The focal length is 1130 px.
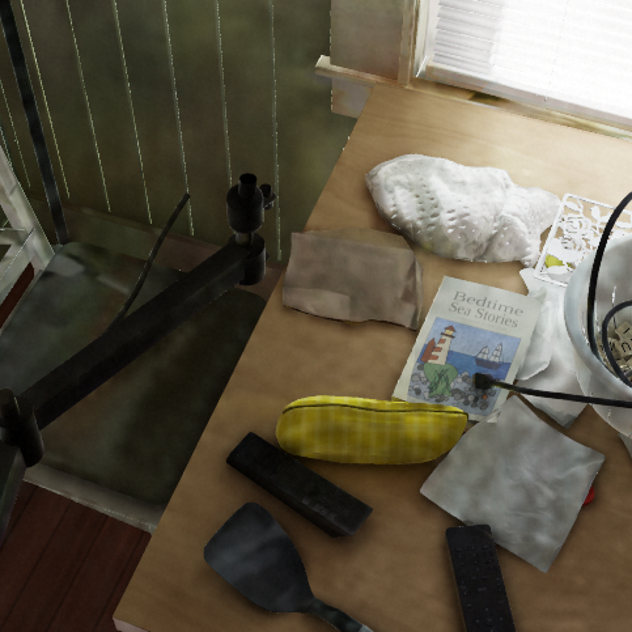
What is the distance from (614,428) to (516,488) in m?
0.153

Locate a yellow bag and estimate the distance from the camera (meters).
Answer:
(309, 435), 1.297 meters

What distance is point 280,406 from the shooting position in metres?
1.371

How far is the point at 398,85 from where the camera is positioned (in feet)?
5.757

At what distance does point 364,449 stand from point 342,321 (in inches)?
8.16

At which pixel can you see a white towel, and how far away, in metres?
(440,213), 1.502 metres

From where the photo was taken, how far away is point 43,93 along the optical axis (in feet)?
6.926

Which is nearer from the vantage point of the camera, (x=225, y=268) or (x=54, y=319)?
(x=225, y=268)

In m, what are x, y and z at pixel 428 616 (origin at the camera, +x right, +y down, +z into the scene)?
(0.118, 0.317, 1.216)

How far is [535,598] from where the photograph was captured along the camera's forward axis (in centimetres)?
123.0

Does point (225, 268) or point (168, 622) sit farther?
point (168, 622)

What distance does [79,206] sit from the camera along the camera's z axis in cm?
233.9

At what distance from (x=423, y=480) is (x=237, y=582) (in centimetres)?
24.9

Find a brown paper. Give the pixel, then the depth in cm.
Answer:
(351, 262), 149.8 cm

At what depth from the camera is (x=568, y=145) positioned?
1.636m

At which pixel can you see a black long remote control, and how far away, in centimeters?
(484, 573), 122.6 centimeters

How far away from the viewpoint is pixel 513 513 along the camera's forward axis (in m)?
1.280

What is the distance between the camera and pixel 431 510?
129.0 centimetres

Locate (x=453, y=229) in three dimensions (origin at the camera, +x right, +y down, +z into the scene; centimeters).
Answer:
(17.9, -11.3, 149.3)

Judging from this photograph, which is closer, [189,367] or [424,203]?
[424,203]

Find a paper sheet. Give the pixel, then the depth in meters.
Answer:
(537, 474), 1.303 meters

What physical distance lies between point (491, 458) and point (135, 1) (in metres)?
1.002
